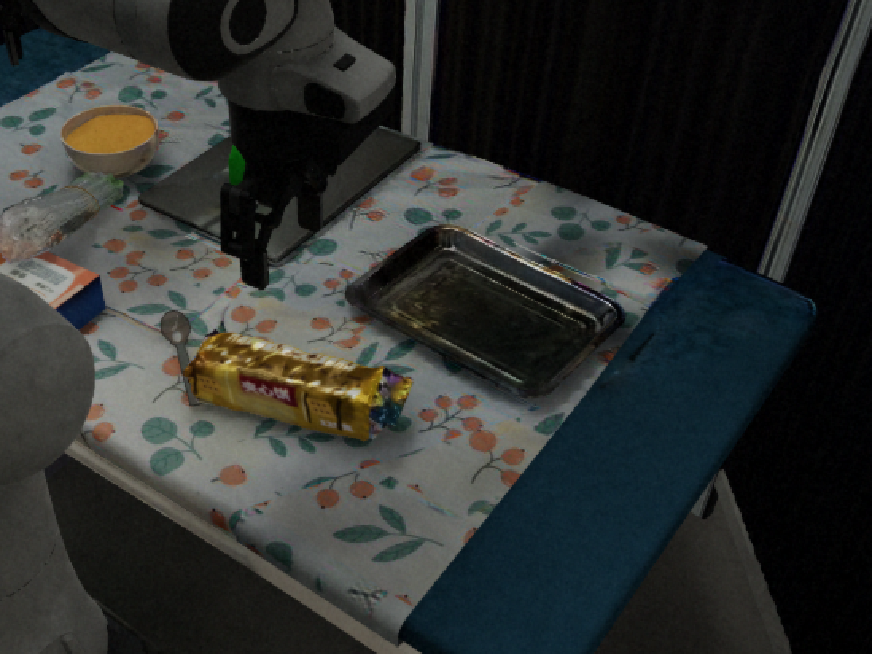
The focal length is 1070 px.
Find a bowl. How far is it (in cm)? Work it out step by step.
Pixel: (107, 163)
Edges: (62, 141), (157, 141)
Apparent span = 157 − 62 = 95 px
Actual span ≈ 12.0 cm
Distance = focal length × actual span ÷ apparent span = 1070 × 12.0 ÷ 95 = 135.2 cm
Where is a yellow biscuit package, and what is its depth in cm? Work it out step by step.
Pixel: (377, 403)
Edges: (189, 362), (401, 410)
Apparent span = √((401 − 189)² + (410 − 362)²) = 217 px
Actual span ≈ 20.4 cm
Distance = focal length × actual span ÷ apparent span = 1070 × 20.4 ÷ 217 = 100.6 cm
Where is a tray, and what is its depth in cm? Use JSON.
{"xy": [489, 319], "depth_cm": 113.5}
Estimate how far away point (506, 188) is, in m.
1.323
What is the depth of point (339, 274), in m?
1.194
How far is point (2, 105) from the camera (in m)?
1.483
